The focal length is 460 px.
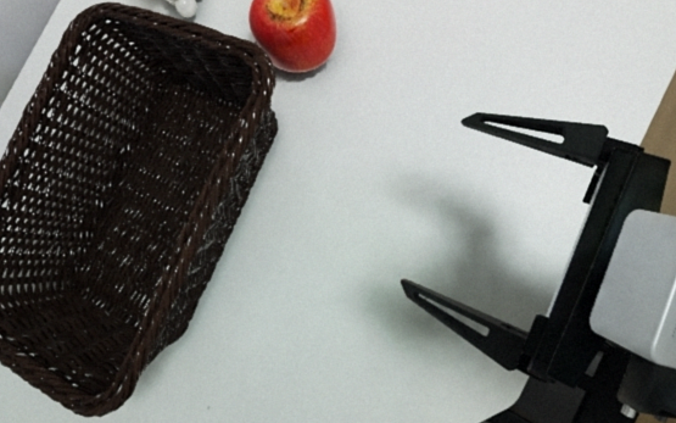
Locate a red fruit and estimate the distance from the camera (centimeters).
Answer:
(288, 23), 37.1 centimeters

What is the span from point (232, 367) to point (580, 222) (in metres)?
0.321

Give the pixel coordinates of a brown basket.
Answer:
(176,49)

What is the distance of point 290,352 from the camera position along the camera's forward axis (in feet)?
1.349

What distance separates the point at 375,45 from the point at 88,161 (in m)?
0.286

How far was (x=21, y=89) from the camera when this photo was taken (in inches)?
19.87

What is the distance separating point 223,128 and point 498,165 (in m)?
0.251

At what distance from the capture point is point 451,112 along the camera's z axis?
1.323ft

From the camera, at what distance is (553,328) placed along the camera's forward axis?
0.212 metres

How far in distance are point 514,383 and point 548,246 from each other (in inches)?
4.36

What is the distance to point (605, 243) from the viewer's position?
0.665 feet

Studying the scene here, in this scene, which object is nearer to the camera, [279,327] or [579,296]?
[579,296]

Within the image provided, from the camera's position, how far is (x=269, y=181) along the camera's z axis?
432 millimetres

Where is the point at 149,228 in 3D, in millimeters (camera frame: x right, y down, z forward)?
(-178, 16, 435)

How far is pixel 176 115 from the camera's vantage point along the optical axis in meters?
0.444

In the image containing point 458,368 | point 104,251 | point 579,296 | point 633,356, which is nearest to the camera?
point 633,356

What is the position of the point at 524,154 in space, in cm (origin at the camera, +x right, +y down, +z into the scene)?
(15.7, -4.9, 38.7)

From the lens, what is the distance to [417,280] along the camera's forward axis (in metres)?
0.395

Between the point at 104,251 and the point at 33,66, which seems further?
the point at 33,66
